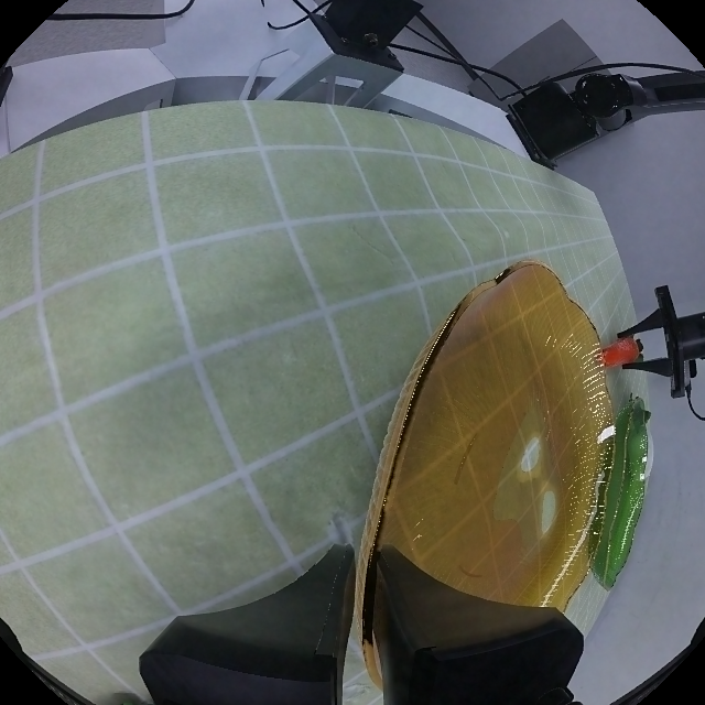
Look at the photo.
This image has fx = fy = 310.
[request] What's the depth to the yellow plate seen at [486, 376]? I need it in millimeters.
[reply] roughly 150 millimeters
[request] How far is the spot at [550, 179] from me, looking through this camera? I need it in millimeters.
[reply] roughly 307 millimeters
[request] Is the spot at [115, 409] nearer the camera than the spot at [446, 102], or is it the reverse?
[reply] the spot at [115, 409]
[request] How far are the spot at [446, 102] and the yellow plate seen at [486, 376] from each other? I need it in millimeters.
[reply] roughly 385 millimeters
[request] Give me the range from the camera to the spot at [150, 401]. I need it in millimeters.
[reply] roughly 78 millimeters
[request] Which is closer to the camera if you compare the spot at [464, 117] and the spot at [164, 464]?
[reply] the spot at [164, 464]
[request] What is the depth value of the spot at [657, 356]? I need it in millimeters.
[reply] roughly 1128 millimeters
